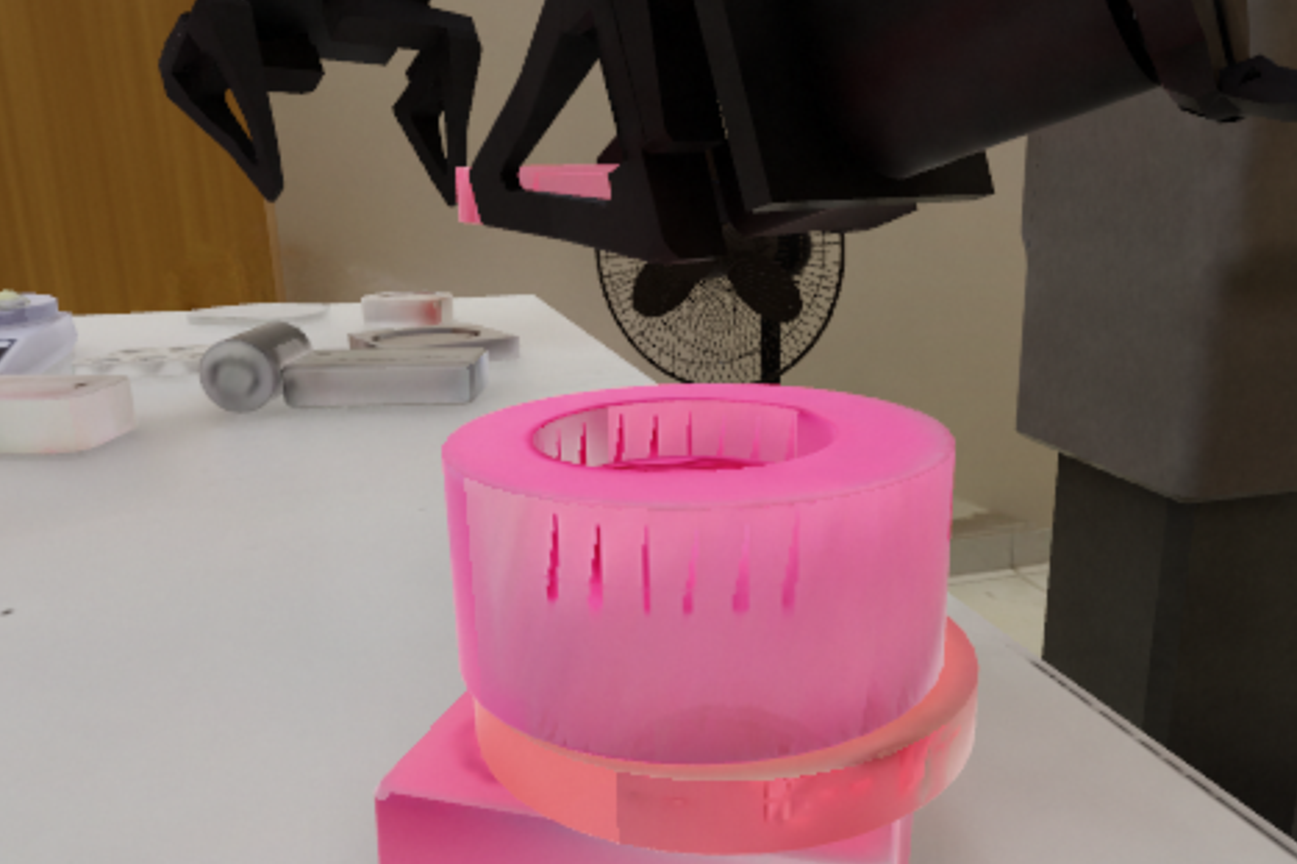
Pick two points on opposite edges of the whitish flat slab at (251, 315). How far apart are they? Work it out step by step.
Actual span ~ 10.2 cm
Edges: (186, 315), (329, 315)
Span in pixels = 329 - 186 = 143 px
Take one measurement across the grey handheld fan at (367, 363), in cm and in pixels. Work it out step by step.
Actual span ~ 12.9 cm
Edges: (200, 370), (488, 359)
Span in pixels = sqrt((488 - 200)**2 + (370 - 359)**2) = 288 px
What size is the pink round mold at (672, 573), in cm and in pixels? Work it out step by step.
Actual span ~ 6.7 cm
Edges: (452, 573), (946, 573)
Span in pixels = 946 - 452 = 494 px
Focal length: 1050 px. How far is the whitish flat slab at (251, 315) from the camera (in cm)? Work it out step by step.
Distance from the camera = focal length * actual span / span in pixels = 1050 * 10.2 / 143 = 74.9 cm
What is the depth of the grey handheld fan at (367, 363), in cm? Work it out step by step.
Distance from the camera = focal length * actual span / span in pixels = 1050 * 12.9 / 288 = 47.0 cm
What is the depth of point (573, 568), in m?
0.128
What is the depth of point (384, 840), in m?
0.148
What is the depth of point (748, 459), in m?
0.181
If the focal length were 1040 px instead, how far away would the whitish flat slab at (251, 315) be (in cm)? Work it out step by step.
Distance from the camera = focal length * actual span / span in pixels = 1040 * 10.2 / 143 = 74.2 cm
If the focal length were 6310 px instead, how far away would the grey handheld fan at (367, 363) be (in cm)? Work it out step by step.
Distance from the camera = focal length * actual span / span in pixels = 6310 * 12.9 / 288 = 282.6 cm
